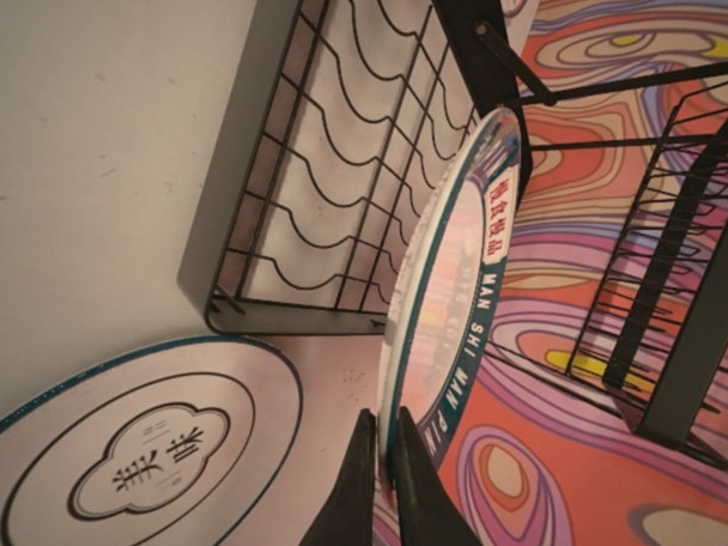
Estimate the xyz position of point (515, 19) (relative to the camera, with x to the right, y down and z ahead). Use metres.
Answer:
(0.222, -0.370, 0.388)

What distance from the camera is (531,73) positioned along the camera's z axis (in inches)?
9.75

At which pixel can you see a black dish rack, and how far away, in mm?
[707, 326], 146 mm

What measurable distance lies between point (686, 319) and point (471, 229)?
0.128 m

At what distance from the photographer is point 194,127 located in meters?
0.148

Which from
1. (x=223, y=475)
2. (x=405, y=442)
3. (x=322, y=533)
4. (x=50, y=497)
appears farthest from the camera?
(x=223, y=475)

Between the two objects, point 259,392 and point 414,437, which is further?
point 259,392

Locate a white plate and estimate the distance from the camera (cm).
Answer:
[448,247], 14.2 cm

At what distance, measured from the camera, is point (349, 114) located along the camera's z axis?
8.70 inches

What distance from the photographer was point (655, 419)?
151 mm

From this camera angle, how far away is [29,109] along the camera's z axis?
0.350 ft

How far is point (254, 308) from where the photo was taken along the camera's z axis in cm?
16.8

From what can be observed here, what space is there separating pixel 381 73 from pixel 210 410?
0.312m

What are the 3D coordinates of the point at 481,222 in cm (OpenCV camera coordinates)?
(8.3, -3.5, 18.4)

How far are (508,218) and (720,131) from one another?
235 mm

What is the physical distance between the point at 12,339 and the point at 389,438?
0.581 ft

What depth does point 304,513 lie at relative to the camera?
0.337 metres

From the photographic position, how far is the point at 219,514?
21.5 cm

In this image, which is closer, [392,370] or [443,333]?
[392,370]
